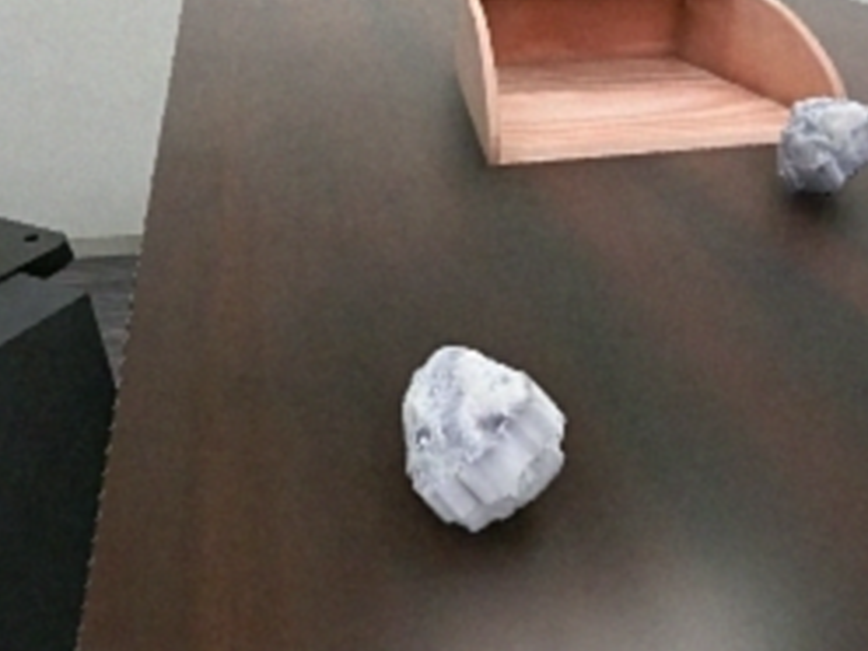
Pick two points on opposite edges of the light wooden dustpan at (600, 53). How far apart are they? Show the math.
Real span ~ 20.3 cm
Endpoints: (455, 65), (815, 37)
Apparent span = sqrt((815 - 455)**2 + (65 - 37)**2) = 361 px
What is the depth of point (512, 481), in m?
0.196
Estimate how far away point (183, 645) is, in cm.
18.3
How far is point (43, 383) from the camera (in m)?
0.304
